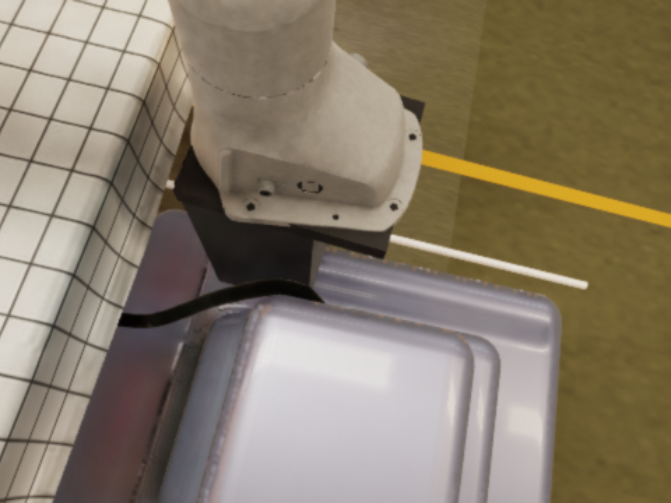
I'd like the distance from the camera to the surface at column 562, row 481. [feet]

3.8ft

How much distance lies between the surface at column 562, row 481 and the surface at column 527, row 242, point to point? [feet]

1.8ft

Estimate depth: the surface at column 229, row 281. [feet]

2.7ft

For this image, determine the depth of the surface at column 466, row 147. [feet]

4.6ft

